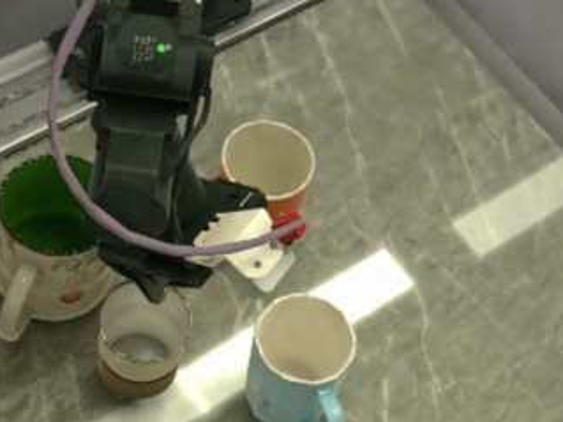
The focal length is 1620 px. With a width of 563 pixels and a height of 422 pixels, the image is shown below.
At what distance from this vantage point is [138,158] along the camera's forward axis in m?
1.12

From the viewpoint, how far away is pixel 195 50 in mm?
1129

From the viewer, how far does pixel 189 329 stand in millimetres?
1326

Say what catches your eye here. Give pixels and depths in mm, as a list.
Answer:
- light blue cup [309, 369]: 1404 mm

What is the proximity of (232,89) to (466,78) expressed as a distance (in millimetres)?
240

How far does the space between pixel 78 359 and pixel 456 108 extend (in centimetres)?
46.3

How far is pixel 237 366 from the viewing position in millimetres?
1409

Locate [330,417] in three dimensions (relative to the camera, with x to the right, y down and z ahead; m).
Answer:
(0.039, 0.163, 1.282)

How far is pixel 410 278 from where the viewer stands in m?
1.48

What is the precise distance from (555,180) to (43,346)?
521mm

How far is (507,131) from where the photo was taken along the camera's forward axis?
5.224 feet

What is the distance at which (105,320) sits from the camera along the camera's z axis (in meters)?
1.36

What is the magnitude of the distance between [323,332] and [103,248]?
0.21 m

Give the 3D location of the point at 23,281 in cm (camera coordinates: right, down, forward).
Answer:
(-20.7, 5.7, 131.1)

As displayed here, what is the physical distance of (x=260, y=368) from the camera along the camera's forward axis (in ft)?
4.27

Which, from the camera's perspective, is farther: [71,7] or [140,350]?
[71,7]
